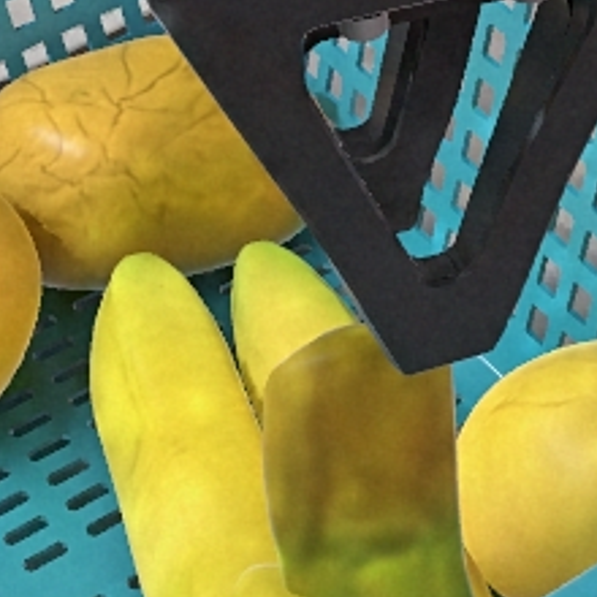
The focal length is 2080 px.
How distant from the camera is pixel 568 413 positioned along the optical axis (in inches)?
14.98

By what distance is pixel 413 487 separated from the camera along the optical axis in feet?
1.05

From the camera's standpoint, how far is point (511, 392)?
39.3 centimetres

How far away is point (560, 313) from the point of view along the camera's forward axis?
444mm

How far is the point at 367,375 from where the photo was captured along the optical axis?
30.6 cm

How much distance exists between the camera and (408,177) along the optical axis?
0.31 meters

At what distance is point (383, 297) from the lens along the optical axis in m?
0.27

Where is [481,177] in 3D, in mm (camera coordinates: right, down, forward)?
(24, -16, 274)

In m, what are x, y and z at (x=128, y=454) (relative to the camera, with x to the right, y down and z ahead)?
(-0.035, 0.033, 0.438)

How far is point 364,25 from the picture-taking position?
236mm

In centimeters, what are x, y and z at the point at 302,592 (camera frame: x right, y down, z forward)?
(0.1, 4.7, 33.1)

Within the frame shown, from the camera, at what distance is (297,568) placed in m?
0.33
